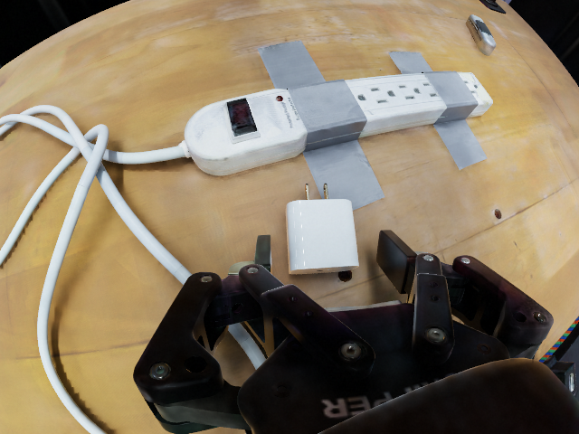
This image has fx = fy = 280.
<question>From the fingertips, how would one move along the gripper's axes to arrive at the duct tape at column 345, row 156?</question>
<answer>Right: 2.7 cm, up: 4.4 cm, forward: 6.0 cm.</answer>
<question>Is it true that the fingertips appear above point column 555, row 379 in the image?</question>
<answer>Yes.</answer>
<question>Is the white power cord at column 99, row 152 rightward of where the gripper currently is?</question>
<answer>No.</answer>
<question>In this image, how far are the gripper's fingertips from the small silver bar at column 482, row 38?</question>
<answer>38.3 cm.</answer>
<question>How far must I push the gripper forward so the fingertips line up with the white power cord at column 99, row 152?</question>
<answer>1.9 cm.</answer>
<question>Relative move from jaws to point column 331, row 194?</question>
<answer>Right: 1.3 cm, up: 1.9 cm, forward: 4.0 cm.</answer>
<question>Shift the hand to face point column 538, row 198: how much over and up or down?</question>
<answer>Right: 25.1 cm, up: 1.7 cm.</answer>
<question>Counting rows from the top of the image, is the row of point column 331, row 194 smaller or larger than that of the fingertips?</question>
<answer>Smaller.</answer>
